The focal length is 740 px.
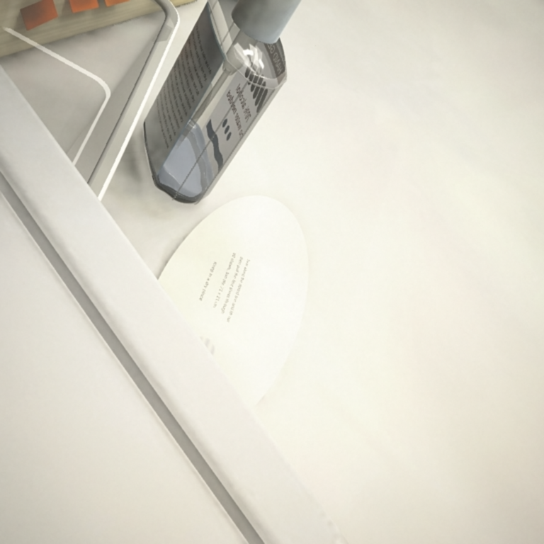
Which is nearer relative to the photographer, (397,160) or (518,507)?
(518,507)

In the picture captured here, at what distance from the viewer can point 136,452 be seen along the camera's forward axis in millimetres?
187

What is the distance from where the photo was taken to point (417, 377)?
0.45m

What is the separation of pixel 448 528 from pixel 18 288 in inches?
11.10

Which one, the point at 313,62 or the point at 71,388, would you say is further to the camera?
the point at 313,62

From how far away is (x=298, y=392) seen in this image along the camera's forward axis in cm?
39.2

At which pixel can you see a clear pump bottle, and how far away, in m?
[214,92], 0.378 m

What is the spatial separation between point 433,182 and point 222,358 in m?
0.30

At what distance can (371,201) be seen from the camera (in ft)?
1.78

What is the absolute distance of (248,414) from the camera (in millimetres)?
208

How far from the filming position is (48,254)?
0.21 m

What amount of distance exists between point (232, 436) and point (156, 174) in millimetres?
251

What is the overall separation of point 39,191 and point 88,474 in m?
0.09

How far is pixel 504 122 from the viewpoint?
30.19 inches

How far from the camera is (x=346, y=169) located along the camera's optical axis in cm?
55.2

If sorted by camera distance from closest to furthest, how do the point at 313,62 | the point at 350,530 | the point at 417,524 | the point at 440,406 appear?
the point at 350,530 < the point at 417,524 < the point at 440,406 < the point at 313,62

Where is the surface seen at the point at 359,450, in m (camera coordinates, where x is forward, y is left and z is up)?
(0.389, -0.046, -0.095)

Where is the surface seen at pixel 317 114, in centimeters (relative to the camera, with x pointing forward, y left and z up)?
(58.0, -3.6, 12.4)
